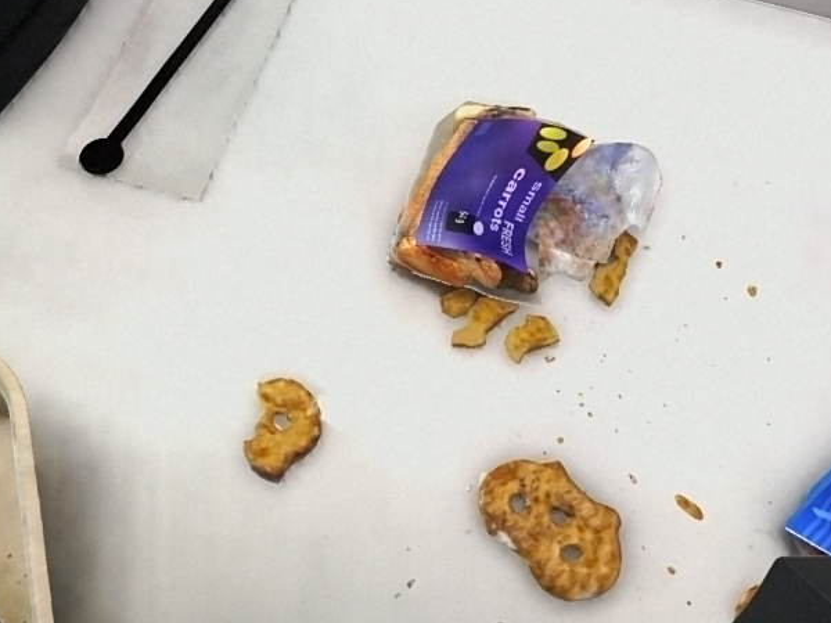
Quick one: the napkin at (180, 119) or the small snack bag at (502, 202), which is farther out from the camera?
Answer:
The napkin
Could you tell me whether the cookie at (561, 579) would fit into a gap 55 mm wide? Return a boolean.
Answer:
True
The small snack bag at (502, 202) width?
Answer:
100 mm
